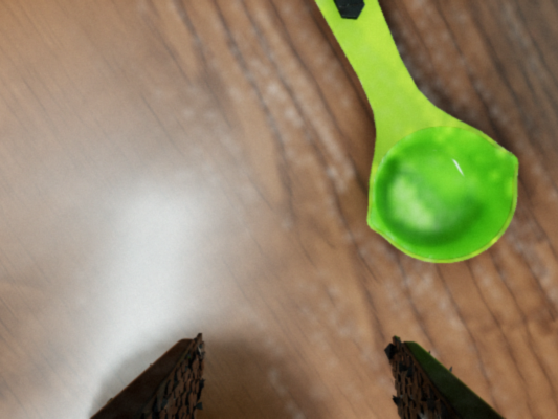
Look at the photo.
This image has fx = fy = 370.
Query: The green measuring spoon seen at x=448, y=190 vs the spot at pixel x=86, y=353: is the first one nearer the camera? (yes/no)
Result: Yes
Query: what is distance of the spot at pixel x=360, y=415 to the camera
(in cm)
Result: 16.7 cm
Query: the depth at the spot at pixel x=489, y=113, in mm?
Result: 140 mm
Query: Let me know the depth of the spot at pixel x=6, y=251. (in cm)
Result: 16.9 cm
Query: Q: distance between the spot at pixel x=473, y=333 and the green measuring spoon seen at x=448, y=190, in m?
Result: 0.063 m
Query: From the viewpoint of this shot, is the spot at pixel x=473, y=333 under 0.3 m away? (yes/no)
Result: Yes
